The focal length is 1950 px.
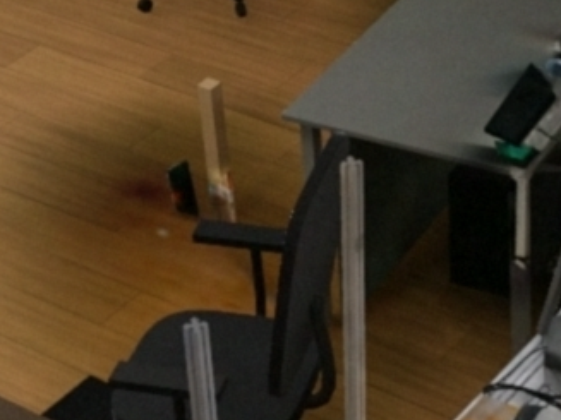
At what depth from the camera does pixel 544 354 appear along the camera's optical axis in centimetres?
428.0

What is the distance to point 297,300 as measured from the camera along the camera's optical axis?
4326 mm

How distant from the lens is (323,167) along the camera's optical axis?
427.8cm

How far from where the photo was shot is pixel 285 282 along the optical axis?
419.5 centimetres

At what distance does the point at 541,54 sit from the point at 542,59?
0.094ft

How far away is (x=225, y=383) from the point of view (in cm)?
435.6

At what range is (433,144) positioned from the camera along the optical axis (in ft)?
16.54

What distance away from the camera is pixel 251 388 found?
4.66 m

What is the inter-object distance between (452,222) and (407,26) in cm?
60.1

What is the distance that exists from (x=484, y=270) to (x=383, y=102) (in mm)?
567

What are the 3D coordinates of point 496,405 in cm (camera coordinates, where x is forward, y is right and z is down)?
(415.9, 46.4, 42.0)

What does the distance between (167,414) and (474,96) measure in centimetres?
127.8

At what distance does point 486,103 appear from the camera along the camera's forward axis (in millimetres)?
5193

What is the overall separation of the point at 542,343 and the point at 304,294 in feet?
1.79

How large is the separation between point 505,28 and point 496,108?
43.8 cm

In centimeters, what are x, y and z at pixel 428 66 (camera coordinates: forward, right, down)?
(537.7, 40.7, -39.7)

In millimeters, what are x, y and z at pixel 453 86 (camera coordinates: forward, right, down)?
(5277, 469, -334)

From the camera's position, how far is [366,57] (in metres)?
5.44
